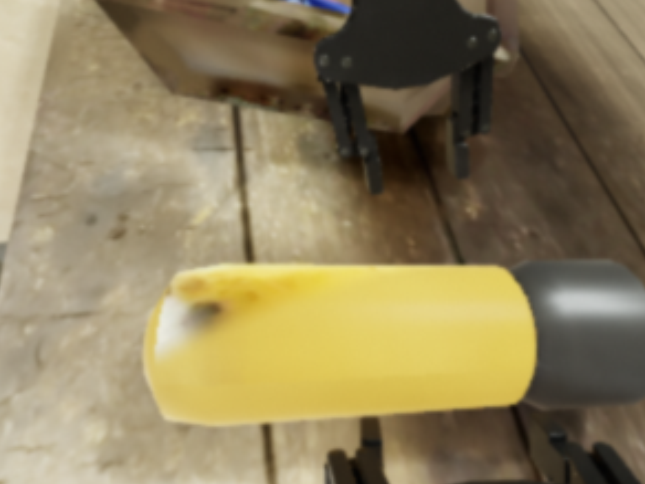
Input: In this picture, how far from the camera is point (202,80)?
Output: 40.2cm.
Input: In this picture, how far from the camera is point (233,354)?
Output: 20.8cm.
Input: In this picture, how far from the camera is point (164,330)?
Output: 21.3cm.
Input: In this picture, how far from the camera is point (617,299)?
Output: 21.9cm.
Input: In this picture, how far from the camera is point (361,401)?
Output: 21.8cm.
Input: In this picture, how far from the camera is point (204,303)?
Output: 21.6cm.
